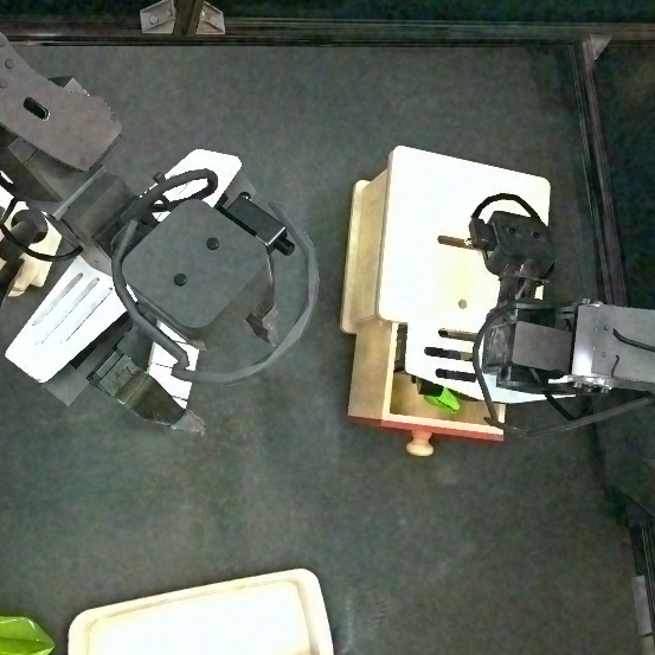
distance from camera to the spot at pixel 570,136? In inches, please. 33.4 inches.
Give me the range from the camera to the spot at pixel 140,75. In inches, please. 27.8 inches.
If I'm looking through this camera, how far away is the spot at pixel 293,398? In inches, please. 28.2 inches.
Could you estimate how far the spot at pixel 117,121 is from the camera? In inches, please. 13.7 inches.
